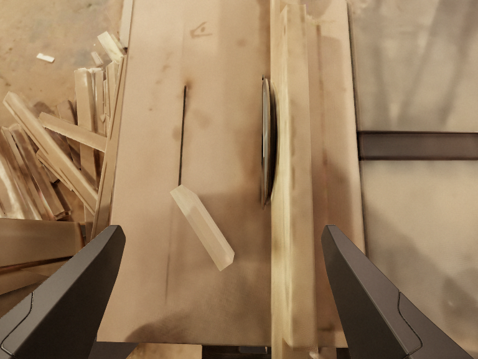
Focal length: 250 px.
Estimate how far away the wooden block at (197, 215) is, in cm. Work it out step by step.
Physical size ≈ 10.4 cm
Opposite edges: (178, 185), (229, 264)
Apparent size = √((229 − 178)² + (264 − 185)²) = 94 px
Distance = focal length × physical size / apparent size = 250 × 10.4 / 94 = 27.7 cm
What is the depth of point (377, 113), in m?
0.42
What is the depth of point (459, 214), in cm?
38.6
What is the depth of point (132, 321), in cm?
35.0
